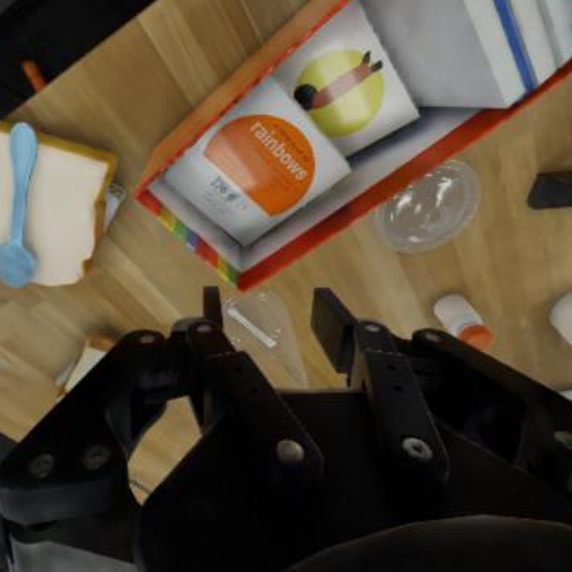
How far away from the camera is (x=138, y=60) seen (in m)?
0.231

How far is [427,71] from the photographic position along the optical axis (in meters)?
0.220

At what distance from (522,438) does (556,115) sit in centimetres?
32.1

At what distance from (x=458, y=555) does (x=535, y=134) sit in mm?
376

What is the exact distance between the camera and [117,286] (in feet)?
1.154

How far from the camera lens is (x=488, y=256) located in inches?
16.01

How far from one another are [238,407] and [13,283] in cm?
29.9

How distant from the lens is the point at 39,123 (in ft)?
0.794

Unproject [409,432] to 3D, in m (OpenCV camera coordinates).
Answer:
(0.024, 0.029, 0.084)

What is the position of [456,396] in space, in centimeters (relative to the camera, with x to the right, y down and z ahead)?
(5.2, 3.4, 13.4)

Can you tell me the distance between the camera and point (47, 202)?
0.816ft

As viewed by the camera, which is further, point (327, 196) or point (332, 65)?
point (327, 196)

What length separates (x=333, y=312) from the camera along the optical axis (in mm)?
152

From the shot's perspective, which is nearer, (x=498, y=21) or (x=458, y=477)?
(x=458, y=477)

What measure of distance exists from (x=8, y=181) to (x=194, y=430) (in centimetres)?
41.5

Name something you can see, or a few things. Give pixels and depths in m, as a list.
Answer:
- red box [399,151]: 0.254 m

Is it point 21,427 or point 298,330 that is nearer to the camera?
point 298,330

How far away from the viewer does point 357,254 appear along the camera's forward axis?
377 millimetres
